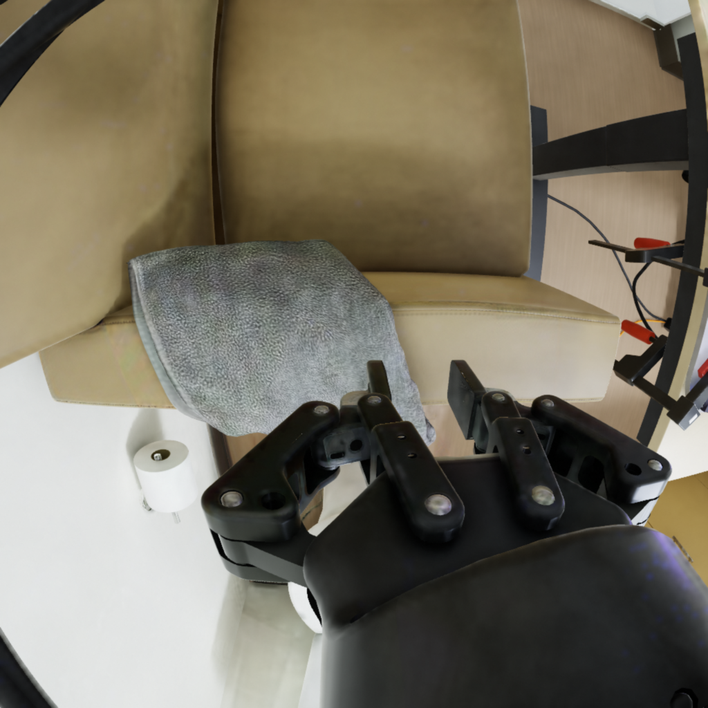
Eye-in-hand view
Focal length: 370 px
Measured from the camera, the closer of the spot at (491, 72) and the spot at (175, 641) is the spot at (491, 72).
Depth comparison of the spot at (595, 352) and the white toilet paper roll near (178, 491): the farther is the white toilet paper roll near (178, 491).
Going straight from the spot at (595, 352) to the white toilet paper roll near (178, 491) covers 71.9 centimetres.
The straight-line distance between the spot at (551, 434) and the spot at (175, 641) is 104.2 centimetres.
Between the spot at (219, 249) and the spot at (301, 384), the distance is 15.8 centimetres.
